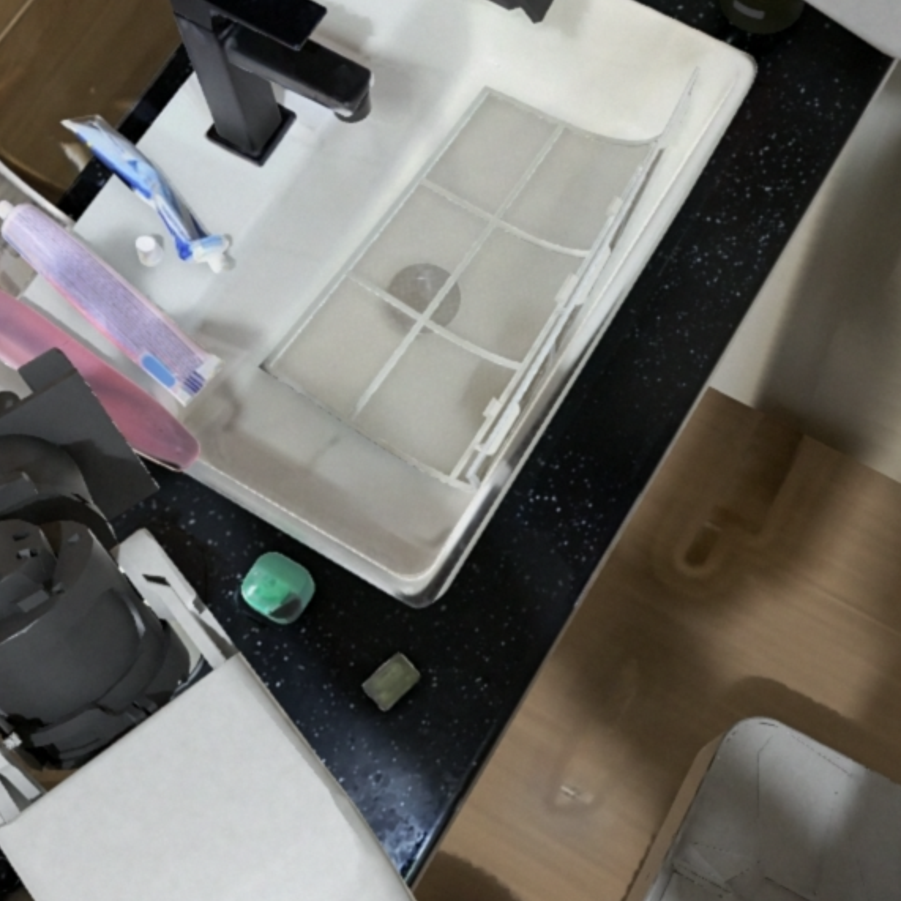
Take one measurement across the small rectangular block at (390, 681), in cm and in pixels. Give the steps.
Actual size ≈ 3.4 cm
Endpoints: (372, 700), (410, 662)
Size in pixels = √((410 - 372)² + (700 - 662)²) = 54 px
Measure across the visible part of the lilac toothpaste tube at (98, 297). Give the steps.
Actual size ≈ 3.4 cm
Endpoints: (83, 315), (119, 274)
Size in pixels = √((119 - 83)² + (315 - 274)²) = 55 px
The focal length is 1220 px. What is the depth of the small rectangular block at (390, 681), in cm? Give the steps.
Distance = focal length × actual size / size in pixels = 1220 × 3.4 / 54 = 76.8 cm
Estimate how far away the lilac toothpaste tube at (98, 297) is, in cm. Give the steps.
Distance = focal length × actual size / size in pixels = 1220 × 3.4 / 55 = 75.4 cm
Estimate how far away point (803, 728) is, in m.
1.573
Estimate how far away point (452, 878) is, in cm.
153.4
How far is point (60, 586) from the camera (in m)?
0.383
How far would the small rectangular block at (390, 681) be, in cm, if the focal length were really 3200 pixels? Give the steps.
Distance = focal length × actual size / size in pixels = 3200 × 3.4 / 54 = 201.5 cm
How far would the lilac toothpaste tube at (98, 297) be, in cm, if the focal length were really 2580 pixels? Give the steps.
Distance = focal length × actual size / size in pixels = 2580 × 3.4 / 55 = 159.5 cm
